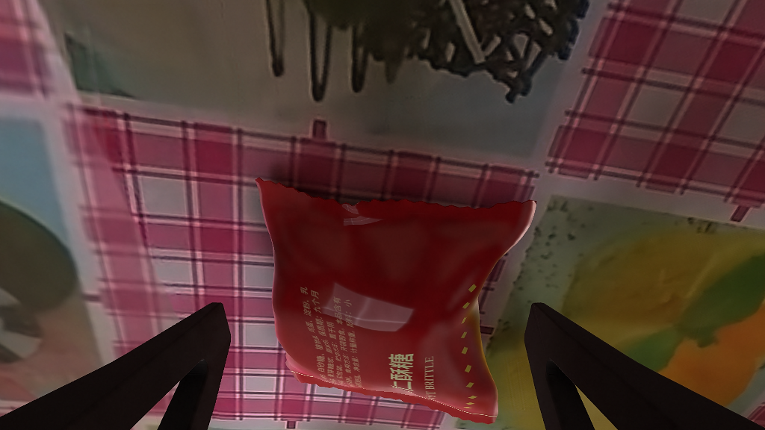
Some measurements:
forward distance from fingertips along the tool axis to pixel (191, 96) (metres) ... 0.02
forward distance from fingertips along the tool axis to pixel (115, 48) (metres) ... 0.02
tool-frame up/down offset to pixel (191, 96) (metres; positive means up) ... +0.06
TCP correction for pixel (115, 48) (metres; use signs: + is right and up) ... (-0.06, +0.07)
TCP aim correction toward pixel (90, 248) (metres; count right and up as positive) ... (-0.08, +0.01)
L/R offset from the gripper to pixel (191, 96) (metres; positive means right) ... -0.05
